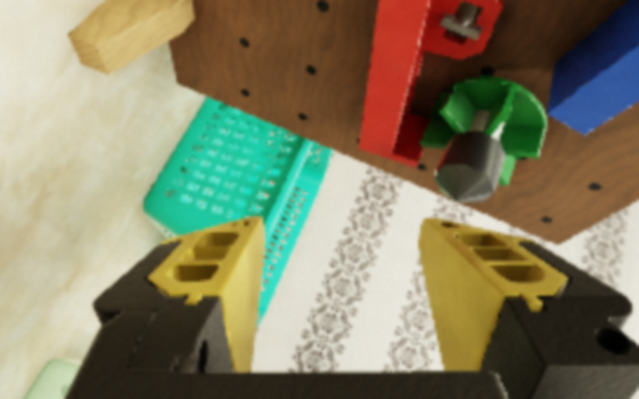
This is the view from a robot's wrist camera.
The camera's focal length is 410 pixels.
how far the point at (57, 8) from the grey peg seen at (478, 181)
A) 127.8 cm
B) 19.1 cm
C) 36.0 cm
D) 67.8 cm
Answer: B
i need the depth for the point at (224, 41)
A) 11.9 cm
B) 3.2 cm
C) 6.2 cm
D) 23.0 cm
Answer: D
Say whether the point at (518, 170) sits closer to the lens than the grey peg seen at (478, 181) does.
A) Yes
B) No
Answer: B
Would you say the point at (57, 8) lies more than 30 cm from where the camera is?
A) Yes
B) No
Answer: B
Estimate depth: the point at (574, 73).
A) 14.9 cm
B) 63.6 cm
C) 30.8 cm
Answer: A
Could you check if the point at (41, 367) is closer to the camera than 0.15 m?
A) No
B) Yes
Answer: A
